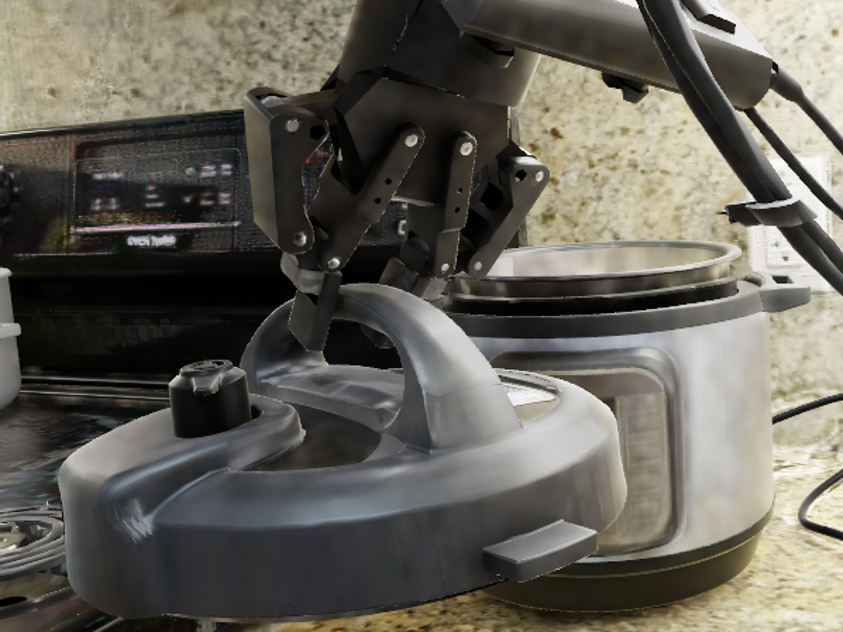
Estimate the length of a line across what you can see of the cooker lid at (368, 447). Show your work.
True size ≈ 21.2 cm
Edges: (60, 497), (608, 409)
Size in the image = √((608 − 60)² + (497 − 409)²) = 555 px
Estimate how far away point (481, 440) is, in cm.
37.3
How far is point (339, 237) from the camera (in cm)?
40.0
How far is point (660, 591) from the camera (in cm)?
61.7
